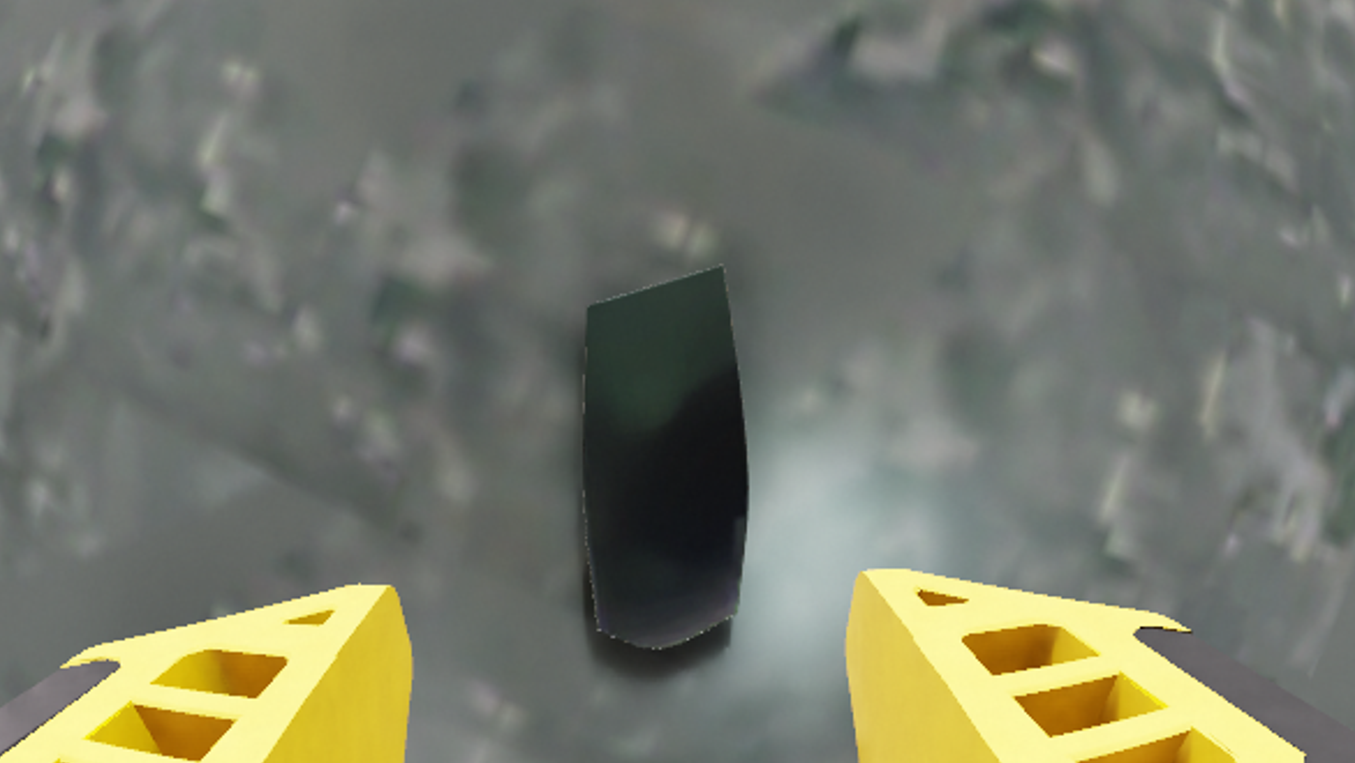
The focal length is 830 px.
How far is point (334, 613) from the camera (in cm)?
7.8
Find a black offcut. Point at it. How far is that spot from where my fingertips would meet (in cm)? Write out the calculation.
Where the fingertips would meet: at (627, 612), depth ≈ 9.1 cm
Black offcut: at (683, 475), depth ≈ 12.9 cm
Ahead = object depth − fingertip depth = 12.9 − 9.1 = 3.8 cm
Right of the fingertips ≈ 1.1 cm
Down from the fingertips ≈ -0.7 cm
Straight-line distance = √(ahead² + right² + down²) = √(3.8² + 1.1² + (-0.7)²) = 4.0 cm
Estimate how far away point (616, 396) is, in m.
0.132
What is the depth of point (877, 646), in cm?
7.8
